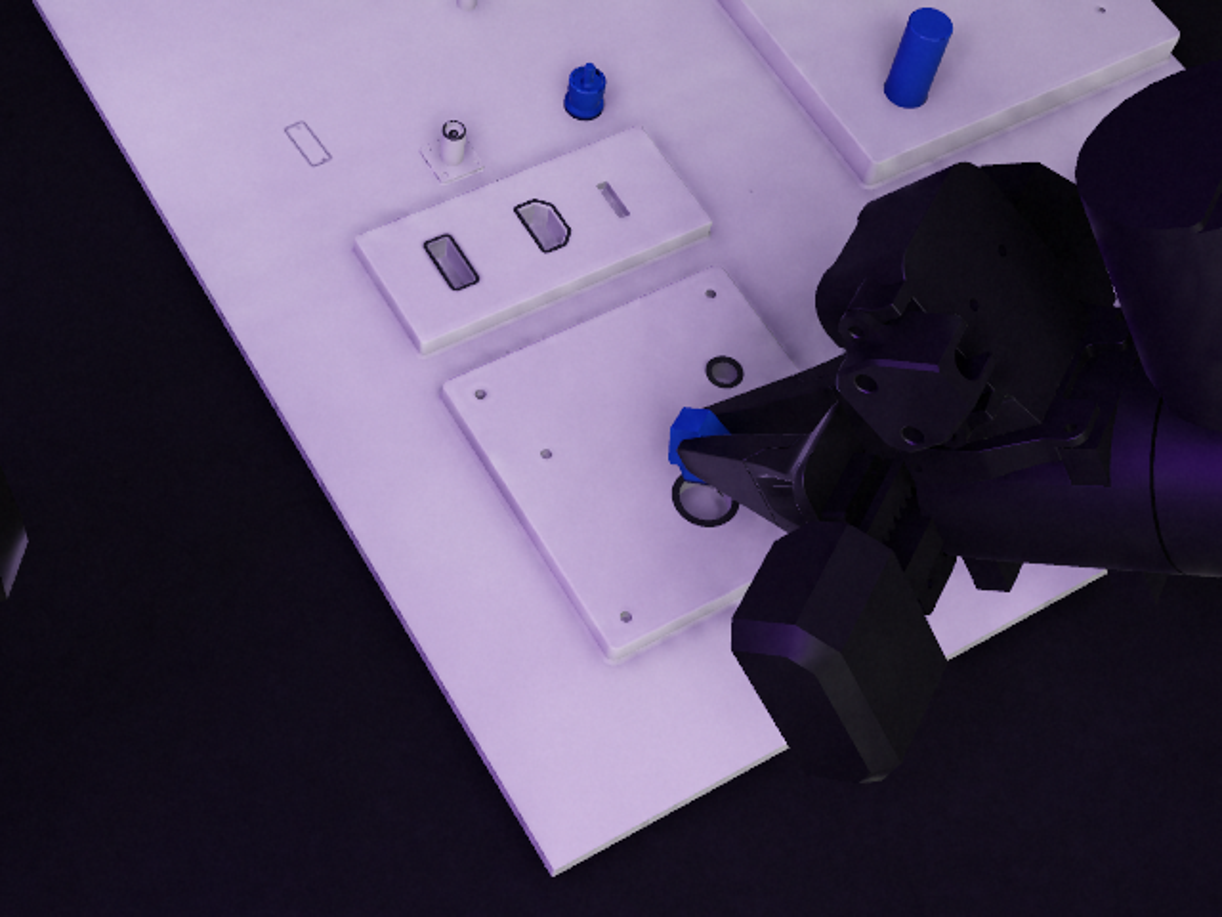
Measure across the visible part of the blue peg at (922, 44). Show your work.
True size ~ 3.8 cm
Edge pixels: (900, 106), (936, 9)
Size in pixels = sqrt((936 - 900)**2 + (106 - 9)**2) = 103 px
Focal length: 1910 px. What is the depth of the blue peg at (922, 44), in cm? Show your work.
Depth = focal length * true size / size in pixels = 1910 * 3.8 / 103 = 70.5 cm
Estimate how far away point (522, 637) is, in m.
0.589
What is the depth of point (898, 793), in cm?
58.5
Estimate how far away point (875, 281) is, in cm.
45.6
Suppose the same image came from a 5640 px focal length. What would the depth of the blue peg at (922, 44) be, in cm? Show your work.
Depth = focal length * true size / size in pixels = 5640 * 3.8 / 103 = 208.1 cm
